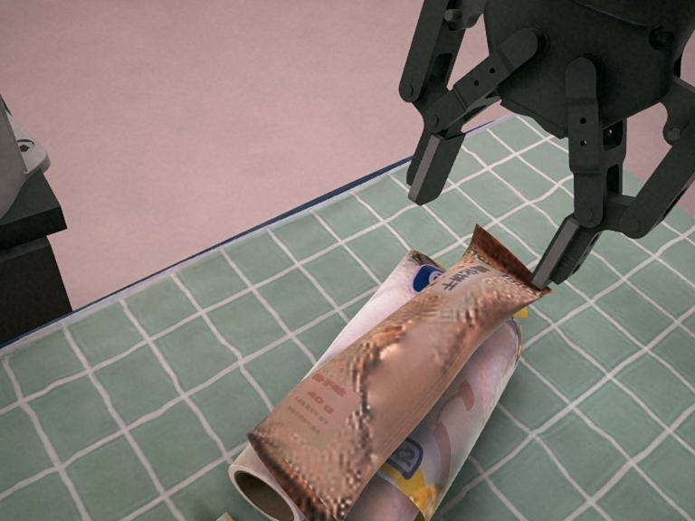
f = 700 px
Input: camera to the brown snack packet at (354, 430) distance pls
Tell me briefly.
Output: 13.1 in, roughly.
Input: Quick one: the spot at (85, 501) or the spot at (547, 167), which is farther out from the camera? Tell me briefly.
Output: The spot at (547, 167) is deeper.
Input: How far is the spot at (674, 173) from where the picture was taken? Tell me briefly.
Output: It's 10.4 in away.
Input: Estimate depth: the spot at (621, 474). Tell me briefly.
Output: It's roughly 16.4 in from the lens.
